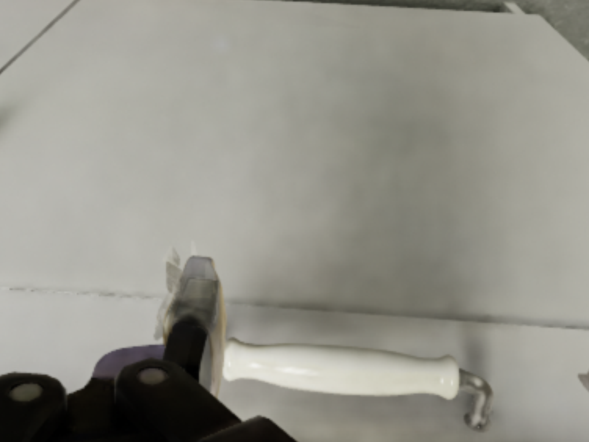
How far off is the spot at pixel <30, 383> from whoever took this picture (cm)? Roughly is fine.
11 centimetres
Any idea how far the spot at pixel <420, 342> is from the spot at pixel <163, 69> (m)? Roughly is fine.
0.42 metres
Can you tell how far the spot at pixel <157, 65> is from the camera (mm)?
681 millimetres
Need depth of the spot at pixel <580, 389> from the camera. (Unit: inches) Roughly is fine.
14 inches
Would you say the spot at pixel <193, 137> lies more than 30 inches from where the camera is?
No
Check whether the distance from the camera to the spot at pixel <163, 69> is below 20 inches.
No
